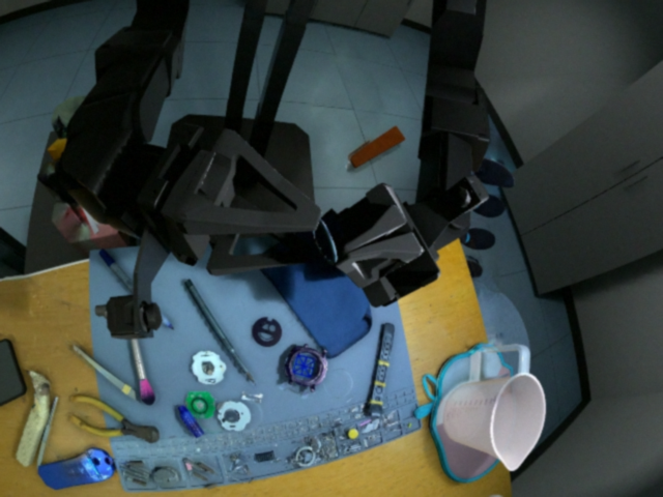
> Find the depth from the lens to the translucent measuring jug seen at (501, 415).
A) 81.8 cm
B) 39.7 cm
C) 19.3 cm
B)
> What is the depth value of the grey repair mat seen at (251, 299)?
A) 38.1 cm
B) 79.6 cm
A)
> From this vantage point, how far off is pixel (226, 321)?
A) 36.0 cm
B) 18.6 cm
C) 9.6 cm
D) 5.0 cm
A)
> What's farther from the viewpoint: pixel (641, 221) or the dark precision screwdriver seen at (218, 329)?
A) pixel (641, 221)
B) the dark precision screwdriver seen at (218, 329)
A)
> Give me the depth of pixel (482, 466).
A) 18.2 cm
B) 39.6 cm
B)
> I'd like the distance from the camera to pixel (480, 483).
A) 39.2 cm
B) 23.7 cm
A)
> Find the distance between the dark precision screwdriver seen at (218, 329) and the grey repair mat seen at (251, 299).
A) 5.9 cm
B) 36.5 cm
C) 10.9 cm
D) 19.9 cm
A)
